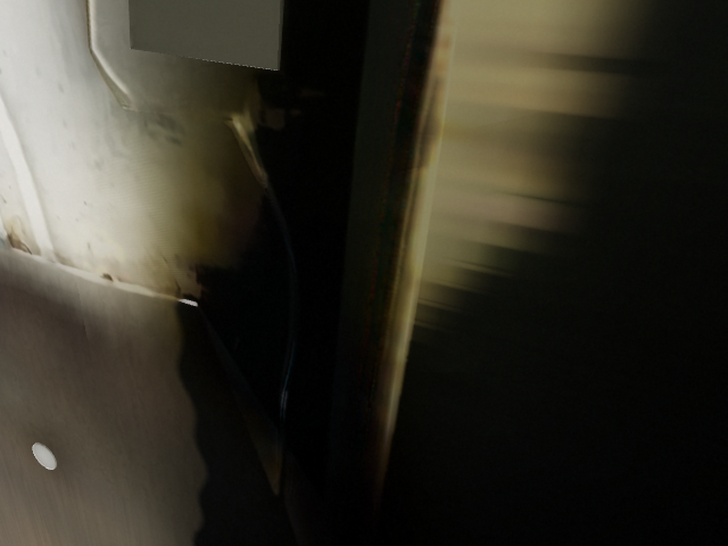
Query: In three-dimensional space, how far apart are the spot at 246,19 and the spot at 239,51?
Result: 0.020 metres
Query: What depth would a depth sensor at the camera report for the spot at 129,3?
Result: 0.311 metres
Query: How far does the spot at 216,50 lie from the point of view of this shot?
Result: 0.303 metres
